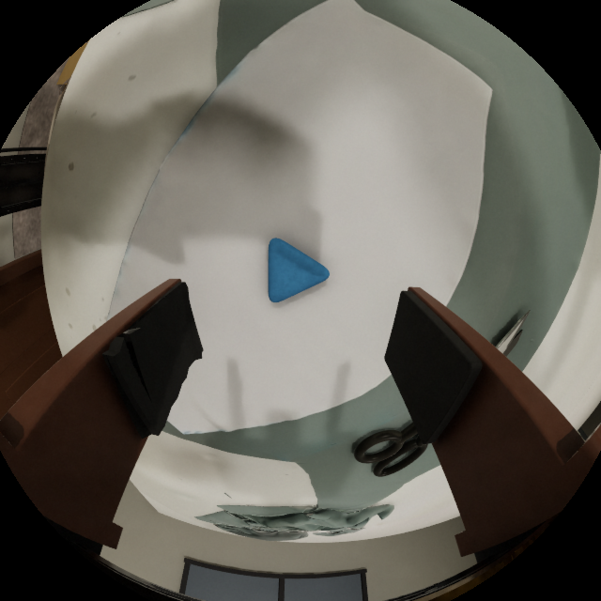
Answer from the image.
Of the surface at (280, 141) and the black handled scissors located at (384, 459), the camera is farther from the black handled scissors located at (384, 459).
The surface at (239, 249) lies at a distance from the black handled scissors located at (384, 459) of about 24.4 cm.
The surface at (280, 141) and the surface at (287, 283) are 7.0 cm apart.
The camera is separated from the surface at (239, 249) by 11.2 cm.
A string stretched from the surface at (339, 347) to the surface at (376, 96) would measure 14.2 cm.
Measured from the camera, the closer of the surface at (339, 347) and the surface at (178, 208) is the surface at (178, 208).
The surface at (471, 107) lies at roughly 7.2 cm from the camera.
